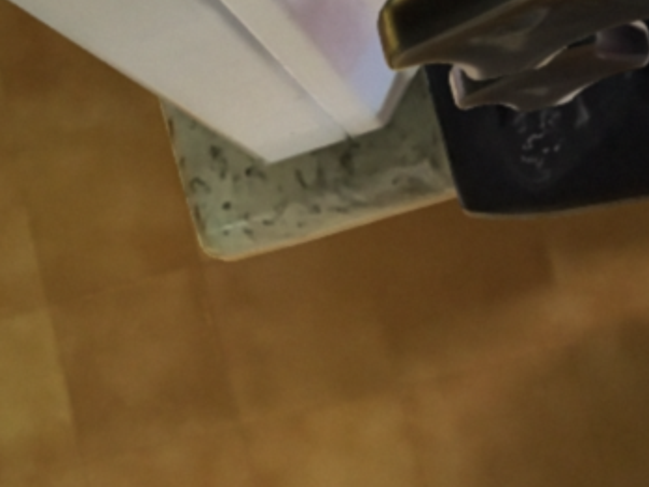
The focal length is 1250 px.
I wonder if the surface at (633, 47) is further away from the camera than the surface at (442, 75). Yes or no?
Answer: No
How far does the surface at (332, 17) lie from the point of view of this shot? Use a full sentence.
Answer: The z-distance from the camera to the surface at (332, 17) is 19.6 inches.
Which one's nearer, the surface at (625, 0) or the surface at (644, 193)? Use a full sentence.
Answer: Between the surface at (625, 0) and the surface at (644, 193), the one more in the foreground is the surface at (625, 0).
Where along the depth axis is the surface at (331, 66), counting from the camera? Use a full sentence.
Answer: Along the camera's viewing axis, the surface at (331, 66) is 21.2 inches out.
